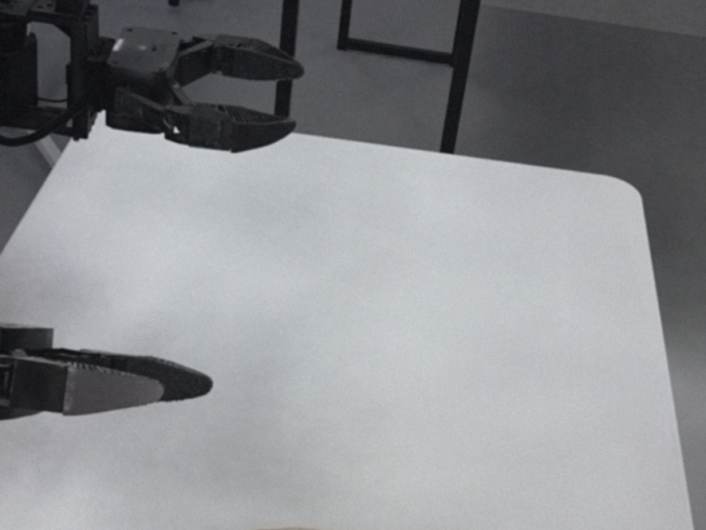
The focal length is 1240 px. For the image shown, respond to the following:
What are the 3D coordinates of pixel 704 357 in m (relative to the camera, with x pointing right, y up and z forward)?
(0.688, -0.180, 2.434)

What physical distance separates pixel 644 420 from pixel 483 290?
0.203 m

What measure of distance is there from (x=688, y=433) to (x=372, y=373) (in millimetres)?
1362

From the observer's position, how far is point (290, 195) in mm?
1244

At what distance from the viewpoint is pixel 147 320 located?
1.059 metres

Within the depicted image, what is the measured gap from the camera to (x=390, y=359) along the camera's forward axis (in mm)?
1046

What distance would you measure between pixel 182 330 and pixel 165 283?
0.069 m

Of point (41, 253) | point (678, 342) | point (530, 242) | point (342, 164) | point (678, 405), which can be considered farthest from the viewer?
point (678, 342)

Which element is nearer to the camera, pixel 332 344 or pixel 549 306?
pixel 332 344

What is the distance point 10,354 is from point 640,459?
1.668ft

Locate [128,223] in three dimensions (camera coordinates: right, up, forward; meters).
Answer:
(-0.212, 0.039, 1.176)

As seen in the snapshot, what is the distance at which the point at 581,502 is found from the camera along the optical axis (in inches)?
36.55

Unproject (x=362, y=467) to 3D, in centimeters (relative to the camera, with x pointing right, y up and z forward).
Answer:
(0.7, -15.3, 93.7)

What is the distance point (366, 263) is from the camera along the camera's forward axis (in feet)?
3.805

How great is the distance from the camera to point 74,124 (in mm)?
982

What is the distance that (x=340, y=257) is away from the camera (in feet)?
3.817

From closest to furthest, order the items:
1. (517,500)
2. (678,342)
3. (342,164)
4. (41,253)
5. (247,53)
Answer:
(517,500)
(247,53)
(41,253)
(342,164)
(678,342)

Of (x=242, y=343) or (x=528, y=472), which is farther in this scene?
(x=242, y=343)

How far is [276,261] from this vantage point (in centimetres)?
114.8

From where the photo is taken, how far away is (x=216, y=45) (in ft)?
3.346

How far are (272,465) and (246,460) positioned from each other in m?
0.020

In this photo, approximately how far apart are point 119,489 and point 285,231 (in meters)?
0.369

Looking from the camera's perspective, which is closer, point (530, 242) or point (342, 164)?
point (530, 242)
